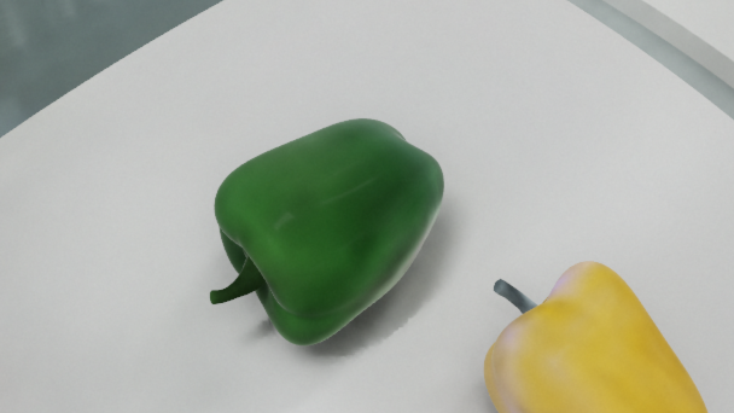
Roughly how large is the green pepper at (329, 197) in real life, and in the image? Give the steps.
Real size ≈ 8.8 cm
Endpoints: (269, 318), (369, 118)
Size in the image = √((369 − 269)² + (318 − 118)²) = 224 px
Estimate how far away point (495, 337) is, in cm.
25.3
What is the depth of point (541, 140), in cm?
30.1
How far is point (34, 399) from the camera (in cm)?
25.8
